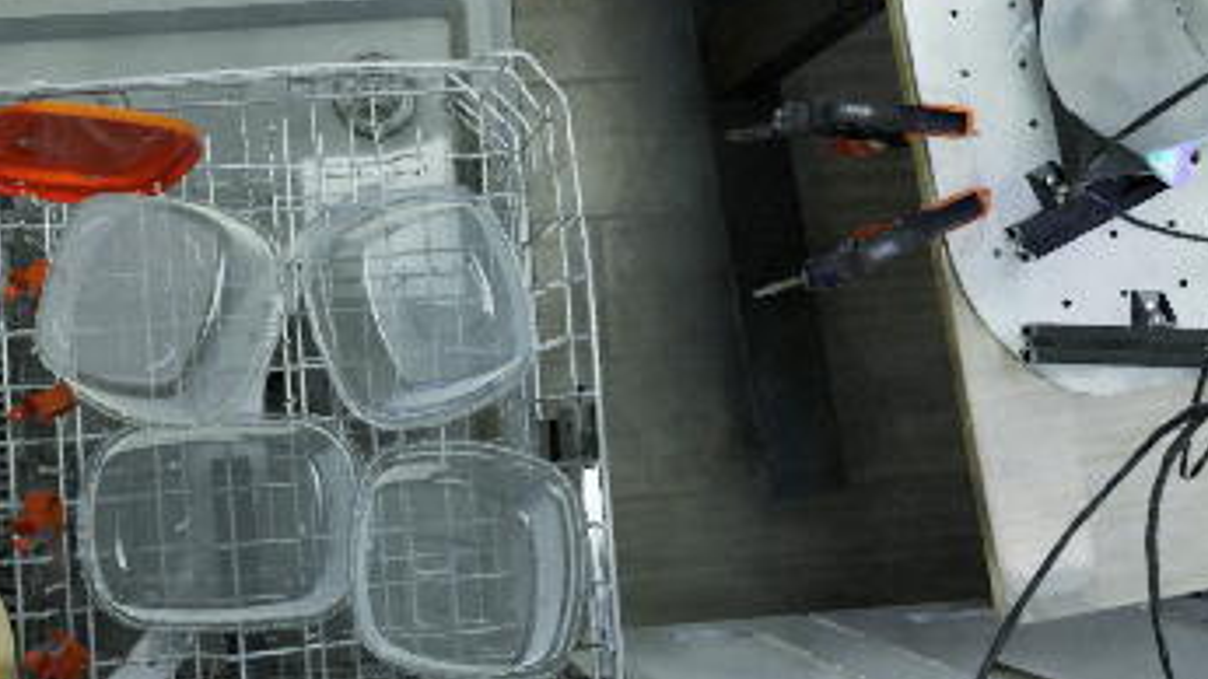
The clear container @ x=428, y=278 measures sixteen centimetres across.
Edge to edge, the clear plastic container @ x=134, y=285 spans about seventeen centimetres.
